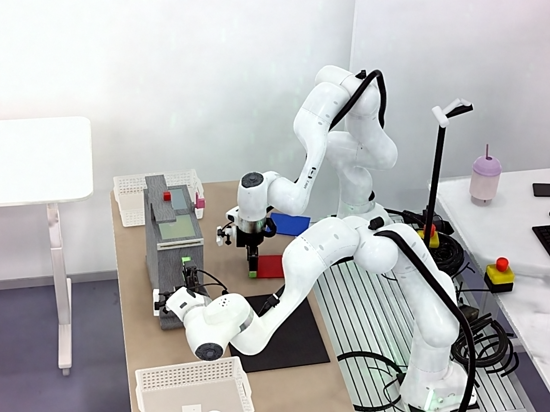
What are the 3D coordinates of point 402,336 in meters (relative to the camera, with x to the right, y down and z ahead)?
(0.406, 0.418, 3.194)

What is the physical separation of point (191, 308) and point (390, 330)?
2.953 feet

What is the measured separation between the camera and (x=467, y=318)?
322.3 centimetres

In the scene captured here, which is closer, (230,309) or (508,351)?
(230,309)

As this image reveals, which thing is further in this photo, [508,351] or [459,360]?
[508,351]

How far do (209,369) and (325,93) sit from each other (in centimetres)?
90.0

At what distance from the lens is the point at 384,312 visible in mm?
3285

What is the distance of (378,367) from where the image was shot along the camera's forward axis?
307.7 centimetres

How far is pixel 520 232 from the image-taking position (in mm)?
3547

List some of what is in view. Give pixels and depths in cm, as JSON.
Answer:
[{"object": "emergency stop button", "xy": [501, 274], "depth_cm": 323.5}, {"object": "white plastic basket", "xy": [132, 217], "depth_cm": 334.5}]

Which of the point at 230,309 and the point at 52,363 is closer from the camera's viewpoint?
the point at 230,309

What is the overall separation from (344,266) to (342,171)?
332 millimetres

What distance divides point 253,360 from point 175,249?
0.39 metres

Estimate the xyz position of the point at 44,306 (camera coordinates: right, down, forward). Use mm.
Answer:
(-1008, 440, 4373)

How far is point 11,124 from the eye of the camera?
387.1cm

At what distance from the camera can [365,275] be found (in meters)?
3.43

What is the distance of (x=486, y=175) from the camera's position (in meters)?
3.57

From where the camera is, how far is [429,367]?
2832 mm
